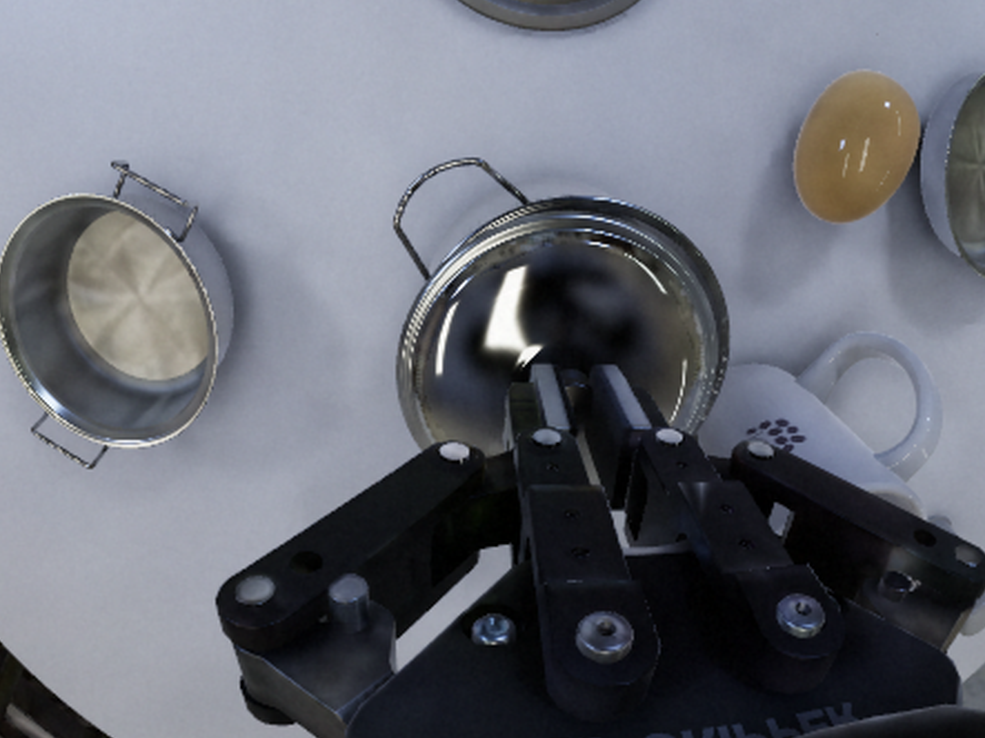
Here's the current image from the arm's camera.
Seen from the wrist camera, the silver pot at (512, 203) sits off the gripper axis vertically, at 2 in up.
To line up with the egg at (872, 112), the gripper must shift right.
Seen from the camera, the silver pot at (512, 203) lies at a depth of 7 in.
Horizontally, the silver pan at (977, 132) is offset from the gripper to the right.
In the camera picture, the vertical way to aim at the egg at (872, 112) is up.
